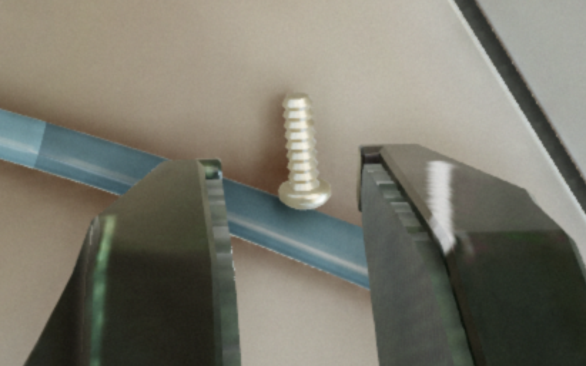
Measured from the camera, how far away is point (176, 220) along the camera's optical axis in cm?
8.7

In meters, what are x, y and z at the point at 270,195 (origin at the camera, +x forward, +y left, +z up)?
(0.121, 0.002, -0.001)

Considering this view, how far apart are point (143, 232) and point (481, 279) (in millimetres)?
21

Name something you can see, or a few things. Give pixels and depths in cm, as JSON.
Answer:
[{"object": "small screw", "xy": [301, 111], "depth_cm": 11.6}]

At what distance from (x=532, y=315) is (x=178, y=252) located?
0.020 metres

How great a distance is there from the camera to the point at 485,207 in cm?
8.5

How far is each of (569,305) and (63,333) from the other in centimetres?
2.9

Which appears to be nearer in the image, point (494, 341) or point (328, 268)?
point (494, 341)

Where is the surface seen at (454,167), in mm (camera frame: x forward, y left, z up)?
(98, -11, 1)

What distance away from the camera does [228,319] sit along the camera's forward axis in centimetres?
7.5

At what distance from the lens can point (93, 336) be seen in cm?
7.2

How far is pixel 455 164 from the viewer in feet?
0.324

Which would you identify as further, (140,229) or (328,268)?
(328,268)

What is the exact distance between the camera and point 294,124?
0.382 feet

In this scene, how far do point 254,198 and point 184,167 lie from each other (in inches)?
0.68

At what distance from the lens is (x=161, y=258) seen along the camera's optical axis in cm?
7.9

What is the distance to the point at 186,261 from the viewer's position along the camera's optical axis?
3.07 inches
